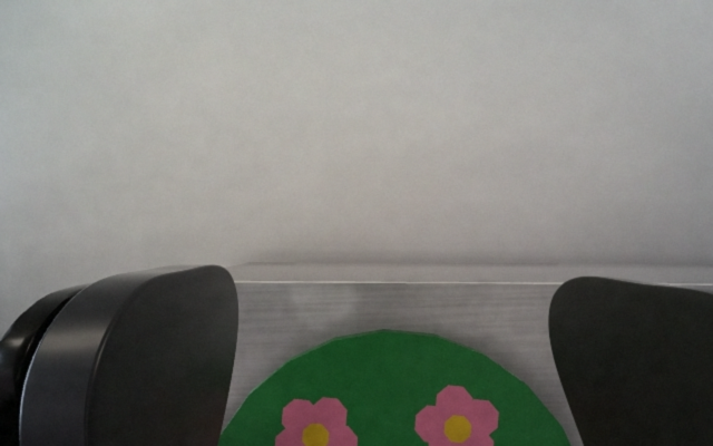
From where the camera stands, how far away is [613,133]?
22.0 cm

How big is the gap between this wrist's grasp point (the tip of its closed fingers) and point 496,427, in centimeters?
6.7

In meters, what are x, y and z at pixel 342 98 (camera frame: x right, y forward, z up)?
(-0.008, 0.224, 0.071)

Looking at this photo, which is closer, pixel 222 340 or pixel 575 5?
pixel 222 340

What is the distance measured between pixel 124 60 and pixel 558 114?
9.93 inches

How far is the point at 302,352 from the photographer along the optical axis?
0.406 ft

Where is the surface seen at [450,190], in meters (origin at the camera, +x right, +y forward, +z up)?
(0.053, 0.221, 0.019)

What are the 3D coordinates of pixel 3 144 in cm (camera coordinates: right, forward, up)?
(-20.6, 22.8, 4.6)

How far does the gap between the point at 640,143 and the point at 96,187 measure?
310 mm

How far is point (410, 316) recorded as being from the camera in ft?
0.41

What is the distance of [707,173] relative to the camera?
0.22 meters

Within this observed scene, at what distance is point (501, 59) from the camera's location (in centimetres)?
22.3

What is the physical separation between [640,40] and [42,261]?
0.36 m

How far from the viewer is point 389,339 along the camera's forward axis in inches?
4.74

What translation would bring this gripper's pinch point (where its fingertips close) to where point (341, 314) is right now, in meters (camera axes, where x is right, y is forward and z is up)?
(-0.012, 0.040, -0.013)

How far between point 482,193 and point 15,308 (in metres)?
0.28

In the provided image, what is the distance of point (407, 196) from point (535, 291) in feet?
0.35

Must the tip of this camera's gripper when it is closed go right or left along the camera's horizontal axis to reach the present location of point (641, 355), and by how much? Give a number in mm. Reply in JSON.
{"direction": "right", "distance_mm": 35}

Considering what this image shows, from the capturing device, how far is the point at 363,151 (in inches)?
8.77

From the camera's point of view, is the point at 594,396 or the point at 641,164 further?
the point at 641,164

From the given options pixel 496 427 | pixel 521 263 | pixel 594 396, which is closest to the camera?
pixel 594 396

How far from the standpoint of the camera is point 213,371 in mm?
67

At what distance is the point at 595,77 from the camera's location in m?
0.22

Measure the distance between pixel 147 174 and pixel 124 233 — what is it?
0.04 metres

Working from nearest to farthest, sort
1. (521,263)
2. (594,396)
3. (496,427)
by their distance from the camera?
1. (594,396)
2. (496,427)
3. (521,263)

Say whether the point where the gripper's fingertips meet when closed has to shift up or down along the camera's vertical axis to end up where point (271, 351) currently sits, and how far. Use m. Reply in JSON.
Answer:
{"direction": "down", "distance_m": 0.025}

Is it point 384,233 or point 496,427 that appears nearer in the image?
point 496,427
